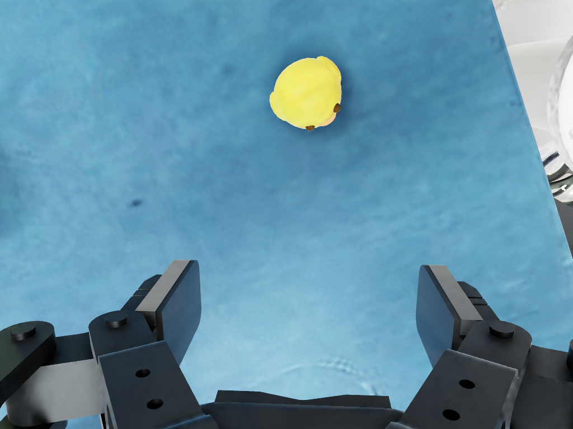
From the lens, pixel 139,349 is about 4 in away.
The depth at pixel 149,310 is 5 in.
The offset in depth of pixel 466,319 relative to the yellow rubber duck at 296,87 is -4 in.
